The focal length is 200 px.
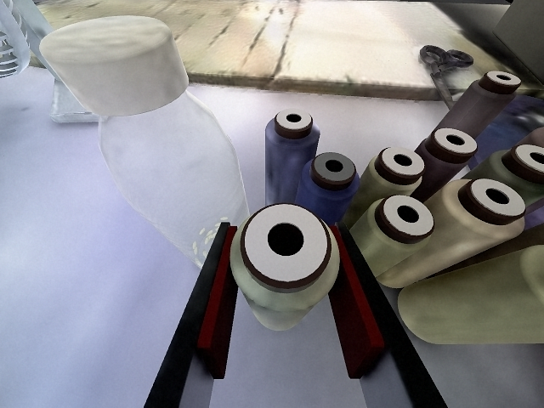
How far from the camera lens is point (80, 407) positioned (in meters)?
0.15

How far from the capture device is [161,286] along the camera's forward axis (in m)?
0.20

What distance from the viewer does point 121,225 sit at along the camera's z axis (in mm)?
234

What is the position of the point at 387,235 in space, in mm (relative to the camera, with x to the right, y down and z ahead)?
(59, 16, 102)

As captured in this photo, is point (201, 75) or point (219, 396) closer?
point (219, 396)

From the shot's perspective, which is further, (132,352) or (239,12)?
(239,12)

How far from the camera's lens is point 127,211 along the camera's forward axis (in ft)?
0.80

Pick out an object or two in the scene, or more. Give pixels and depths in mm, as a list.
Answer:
- grey-brown thread cone (487,95): 168 mm
- pale green thread cone (285,262): 53 mm

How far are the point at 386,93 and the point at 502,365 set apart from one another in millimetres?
409

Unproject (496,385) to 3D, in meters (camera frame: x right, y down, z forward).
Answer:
(0.176, 0.142, 0.155)

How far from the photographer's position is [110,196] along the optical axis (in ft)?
0.84

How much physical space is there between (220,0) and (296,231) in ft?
3.27

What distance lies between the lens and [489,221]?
0.10 m

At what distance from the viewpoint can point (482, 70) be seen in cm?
40.0

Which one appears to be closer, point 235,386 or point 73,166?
point 235,386

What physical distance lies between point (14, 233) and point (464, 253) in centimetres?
42.6

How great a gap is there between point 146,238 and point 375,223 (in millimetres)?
232

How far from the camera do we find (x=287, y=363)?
6.41 inches
